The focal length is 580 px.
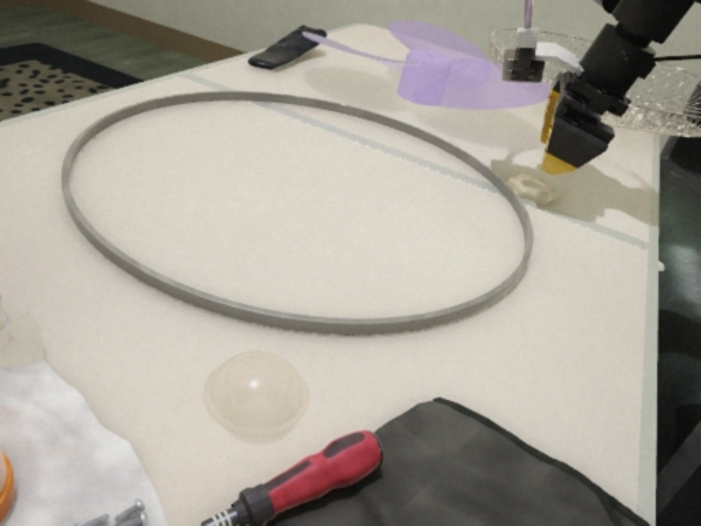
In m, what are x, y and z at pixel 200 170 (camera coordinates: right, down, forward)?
(-0.144, -0.089, 0.563)

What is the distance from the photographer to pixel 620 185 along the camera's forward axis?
746 mm

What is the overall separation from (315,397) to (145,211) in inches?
9.23

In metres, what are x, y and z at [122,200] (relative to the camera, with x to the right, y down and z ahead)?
(-0.192, -0.053, 0.492)

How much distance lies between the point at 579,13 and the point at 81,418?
2.048 meters

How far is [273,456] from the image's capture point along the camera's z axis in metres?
0.314

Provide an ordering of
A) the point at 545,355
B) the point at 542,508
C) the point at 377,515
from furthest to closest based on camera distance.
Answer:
the point at 545,355 > the point at 542,508 > the point at 377,515

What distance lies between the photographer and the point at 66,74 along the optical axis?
2022 millimetres

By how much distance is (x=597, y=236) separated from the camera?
0.612 meters

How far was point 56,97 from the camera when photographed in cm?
185.1

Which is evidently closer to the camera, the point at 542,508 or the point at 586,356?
the point at 542,508

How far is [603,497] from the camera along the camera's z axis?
32.0 centimetres

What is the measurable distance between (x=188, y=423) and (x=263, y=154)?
1.186ft

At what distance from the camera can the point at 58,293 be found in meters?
0.385

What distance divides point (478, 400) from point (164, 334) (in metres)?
0.206

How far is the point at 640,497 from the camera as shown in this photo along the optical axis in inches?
13.35

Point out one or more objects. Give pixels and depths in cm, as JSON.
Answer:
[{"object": "grey hoop", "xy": [75, 147], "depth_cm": 53.1}, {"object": "wire fan grille", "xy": [641, 113], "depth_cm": 100.7}, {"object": "translucent cap", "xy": [262, 400], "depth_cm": 30.5}, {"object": "lilac fan blade", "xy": [449, 73], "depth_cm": 84.8}, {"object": "cream nut ring", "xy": [536, 182], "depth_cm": 68.1}]

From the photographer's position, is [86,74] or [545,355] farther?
[86,74]
